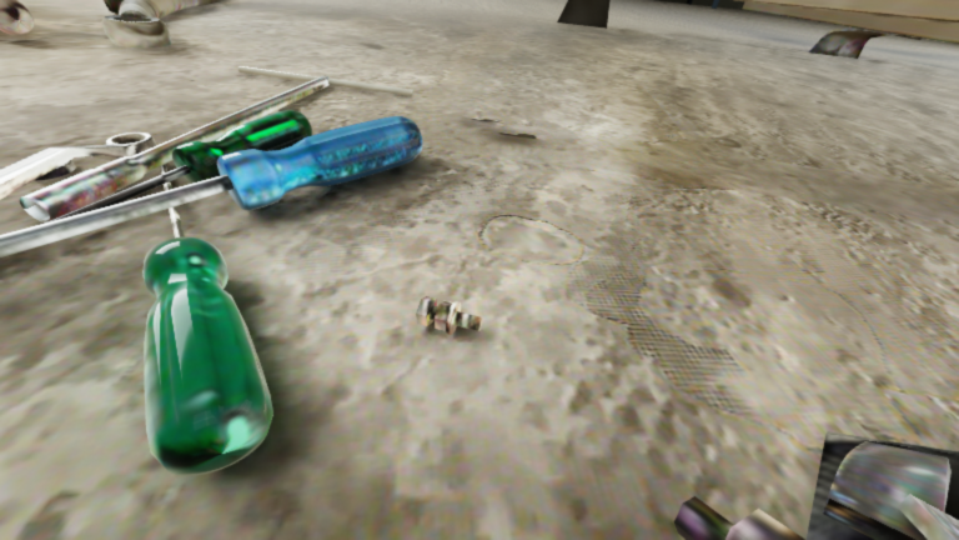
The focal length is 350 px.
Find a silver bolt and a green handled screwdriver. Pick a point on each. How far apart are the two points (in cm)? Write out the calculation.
Silver bolt: at (450, 313), depth ≈ 14.1 cm
Green handled screwdriver: at (194, 309), depth ≈ 11.5 cm
Offset in the image plane ≈ 8.1 cm
Depth offset = 14.1 − 11.5 = 2.6 cm
Distance = √(offset in the image plane² + depth offset²) = √(8.1² + 2.6²) = 8.5 cm
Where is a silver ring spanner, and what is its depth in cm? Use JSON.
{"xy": [125, 149], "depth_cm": 22.8}
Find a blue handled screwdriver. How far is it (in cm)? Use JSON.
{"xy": [377, 149], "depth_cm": 23.3}
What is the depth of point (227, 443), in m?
0.095
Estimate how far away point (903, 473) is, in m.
0.080
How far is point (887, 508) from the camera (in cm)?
6.5
